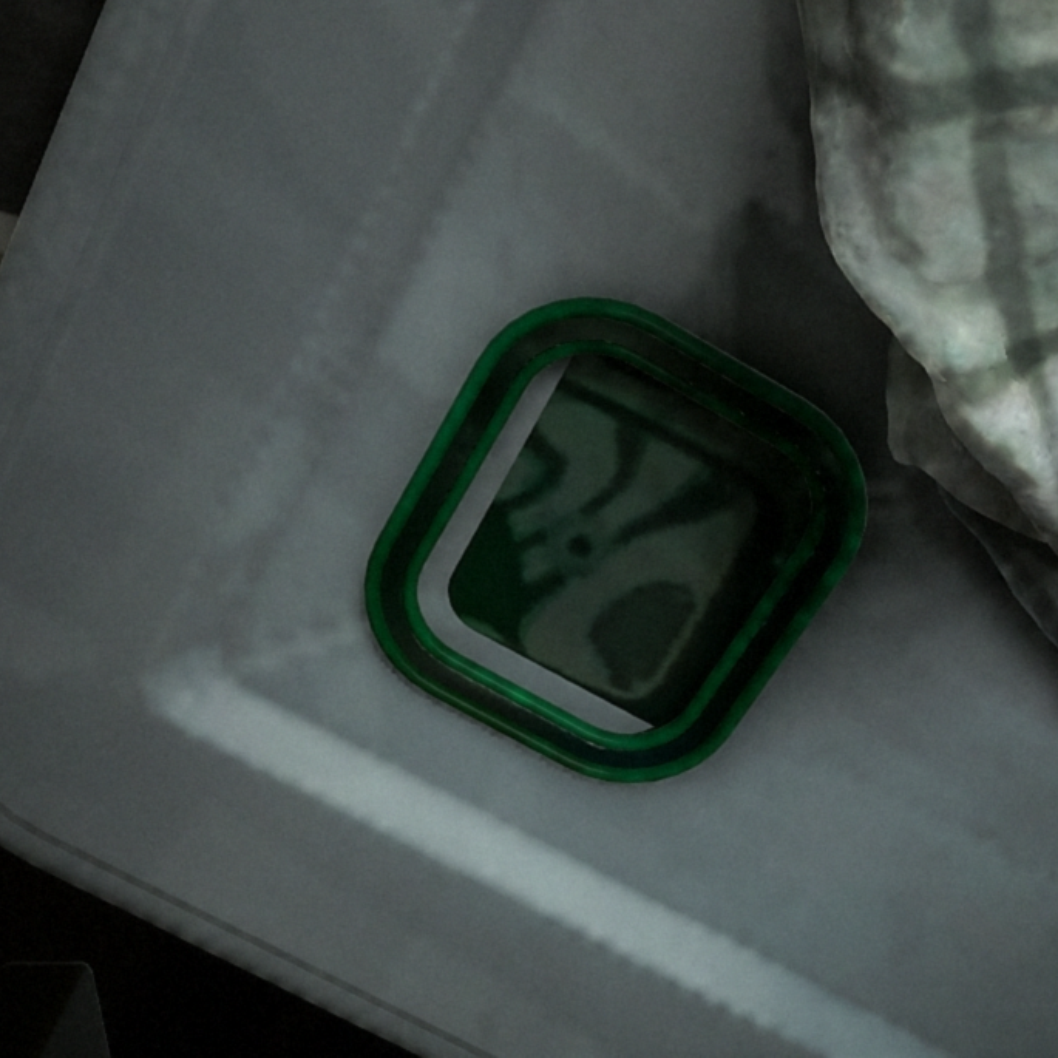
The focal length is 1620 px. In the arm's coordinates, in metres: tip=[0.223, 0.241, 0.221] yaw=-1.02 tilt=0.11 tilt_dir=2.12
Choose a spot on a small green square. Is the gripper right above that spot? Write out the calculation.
Small green square: pixel (661, 553)
Spot straight below the gripper: (740, 381)
Offset right in the picture ≈ -0.015 m
Offset up in the picture ≈ -0.038 m
Picture right, in the arm's axes = (cos(yaw), sin(yaw)) = (cos(-1.02), sin(-1.02)) = (0.523, -0.852)
Picture up, in the arm's axes = (-sin(yaw), cos(yaw)) = (0.852, 0.523)
Move = offset right × picture right + offset up × picture up = -0.015 × (0.523, -0.852) + (-0.038) × (0.852, 0.523) = (-0.040, -0.007) m
Target = tip + move = (0.223, 0.241) + (-0.040, -0.007) = (0.183, 0.234) m
Distance to move = √((-0.040)² + (-0.007)²) = 0.041 m
Lined up (within 0.02 m)? 0.041 ≥ 0.02, so no
